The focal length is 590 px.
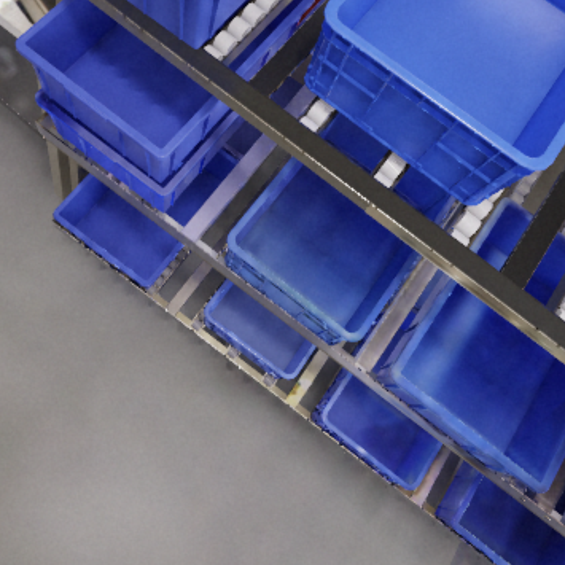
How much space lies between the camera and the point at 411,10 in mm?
923

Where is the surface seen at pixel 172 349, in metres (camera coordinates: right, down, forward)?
(-0.373, 0.217, 2.000)

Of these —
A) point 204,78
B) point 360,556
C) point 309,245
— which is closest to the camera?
point 204,78

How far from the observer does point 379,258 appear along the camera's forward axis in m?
1.410

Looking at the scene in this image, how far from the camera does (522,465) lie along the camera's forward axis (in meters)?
1.272

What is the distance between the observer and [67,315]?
1938 mm

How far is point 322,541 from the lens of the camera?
76.59 inches

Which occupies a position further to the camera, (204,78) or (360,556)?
(360,556)

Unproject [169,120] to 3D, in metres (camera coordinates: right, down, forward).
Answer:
(-0.242, -0.346, 1.211)

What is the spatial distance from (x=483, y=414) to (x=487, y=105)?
732 mm

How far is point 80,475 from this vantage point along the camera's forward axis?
1.807m

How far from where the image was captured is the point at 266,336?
1892mm

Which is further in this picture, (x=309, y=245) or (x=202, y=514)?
(x=202, y=514)

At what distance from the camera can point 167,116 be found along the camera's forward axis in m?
1.212

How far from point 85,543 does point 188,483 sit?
0.331 m

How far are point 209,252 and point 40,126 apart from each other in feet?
1.620

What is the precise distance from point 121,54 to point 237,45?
44.7 cm

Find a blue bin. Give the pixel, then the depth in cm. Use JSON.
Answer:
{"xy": [481, 51], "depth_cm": 92.9}
